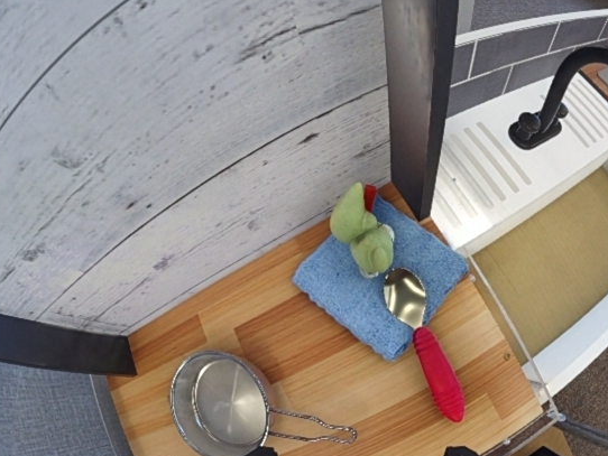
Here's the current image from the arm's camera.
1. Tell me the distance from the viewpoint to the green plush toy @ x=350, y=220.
about 8.1 inches
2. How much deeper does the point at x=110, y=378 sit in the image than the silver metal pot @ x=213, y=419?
about 1.8 inches
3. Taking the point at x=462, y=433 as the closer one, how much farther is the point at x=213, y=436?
about 2.0 inches
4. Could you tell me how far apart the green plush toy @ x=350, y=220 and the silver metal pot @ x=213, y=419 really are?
about 8.4 inches
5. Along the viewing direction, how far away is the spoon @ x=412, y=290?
about 8.7 inches
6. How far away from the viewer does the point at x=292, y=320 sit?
about 9.8 inches
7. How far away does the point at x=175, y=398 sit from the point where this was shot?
about 8.9 inches
